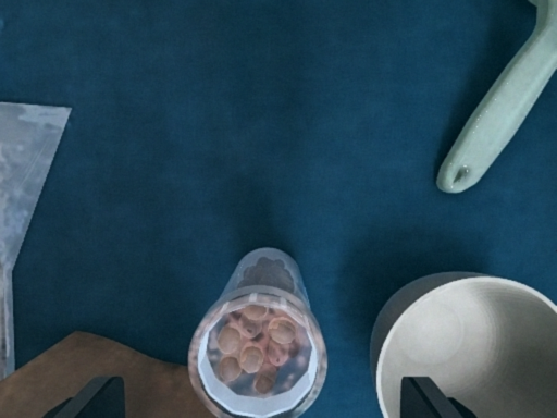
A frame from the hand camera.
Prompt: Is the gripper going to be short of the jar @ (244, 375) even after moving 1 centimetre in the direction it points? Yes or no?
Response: Yes

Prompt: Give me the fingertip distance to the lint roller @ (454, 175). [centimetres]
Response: Around 18.7 centimetres, I'd say.

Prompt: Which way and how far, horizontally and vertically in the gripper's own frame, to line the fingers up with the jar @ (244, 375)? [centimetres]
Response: It's 1.0 centimetres to the left and 1.6 centimetres down in the gripper's frame.

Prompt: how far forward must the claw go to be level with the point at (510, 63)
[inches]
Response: 3.8 inches.

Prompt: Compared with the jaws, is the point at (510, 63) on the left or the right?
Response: Confirmed: right.

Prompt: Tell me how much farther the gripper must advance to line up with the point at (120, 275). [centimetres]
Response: It's 12.2 centimetres.

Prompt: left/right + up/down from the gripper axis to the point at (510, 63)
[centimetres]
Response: The alignment correction needed for the point at (510, 63) in the gripper's frame is 15.8 centimetres to the right and 14.9 centimetres up.

